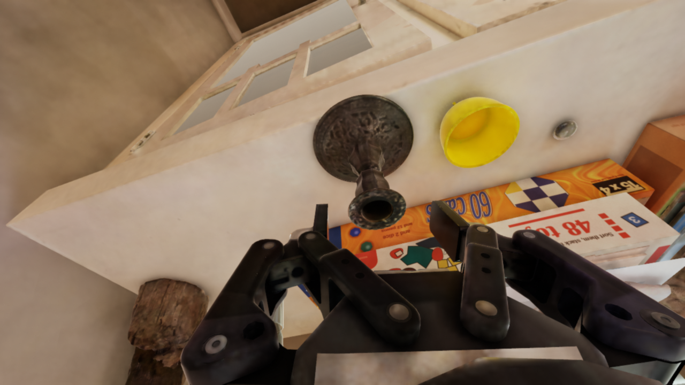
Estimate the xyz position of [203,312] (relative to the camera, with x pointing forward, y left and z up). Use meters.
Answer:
(0.392, 0.214, -0.184)

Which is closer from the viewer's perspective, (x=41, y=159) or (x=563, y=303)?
(x=563, y=303)

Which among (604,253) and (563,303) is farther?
(604,253)

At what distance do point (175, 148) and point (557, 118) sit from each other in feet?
1.28

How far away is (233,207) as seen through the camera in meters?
0.29

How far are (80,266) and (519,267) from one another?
1.677 feet

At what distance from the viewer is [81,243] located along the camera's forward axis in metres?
0.32

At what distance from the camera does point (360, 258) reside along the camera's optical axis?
0.891 feet

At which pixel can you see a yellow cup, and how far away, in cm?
(461, 136), 24.1 cm

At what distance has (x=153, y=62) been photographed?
0.59 metres

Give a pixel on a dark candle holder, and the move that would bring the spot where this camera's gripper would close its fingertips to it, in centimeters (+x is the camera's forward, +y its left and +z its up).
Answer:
(346, 147), offset (5.4, 2.0, 5.2)

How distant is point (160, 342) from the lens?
334 mm

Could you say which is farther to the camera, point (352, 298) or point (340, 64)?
point (340, 64)

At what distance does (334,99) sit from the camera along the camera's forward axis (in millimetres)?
239

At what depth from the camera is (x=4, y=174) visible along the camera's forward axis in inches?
12.19

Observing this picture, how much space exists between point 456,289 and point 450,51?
22.4cm

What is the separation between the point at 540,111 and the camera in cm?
23.1

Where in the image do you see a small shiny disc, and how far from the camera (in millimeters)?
(570, 126), 234 millimeters

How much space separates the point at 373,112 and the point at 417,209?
0.454 feet

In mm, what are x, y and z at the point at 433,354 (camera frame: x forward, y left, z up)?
(65, -23, -41)
